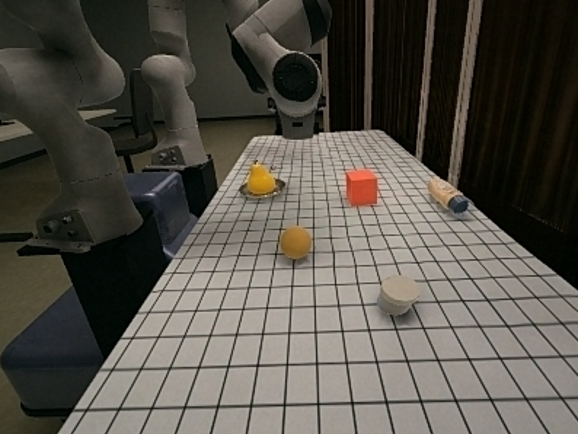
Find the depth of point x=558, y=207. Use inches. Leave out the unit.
33.0
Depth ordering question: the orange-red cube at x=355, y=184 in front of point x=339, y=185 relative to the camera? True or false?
True.
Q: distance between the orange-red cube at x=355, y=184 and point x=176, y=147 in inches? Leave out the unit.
27.4
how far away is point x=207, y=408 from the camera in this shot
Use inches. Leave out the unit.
14.3
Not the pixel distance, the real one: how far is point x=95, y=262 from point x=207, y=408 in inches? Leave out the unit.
19.2
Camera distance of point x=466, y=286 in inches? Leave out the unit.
18.7
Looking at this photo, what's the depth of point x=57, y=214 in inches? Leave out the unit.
26.0
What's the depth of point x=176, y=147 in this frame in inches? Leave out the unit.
42.6
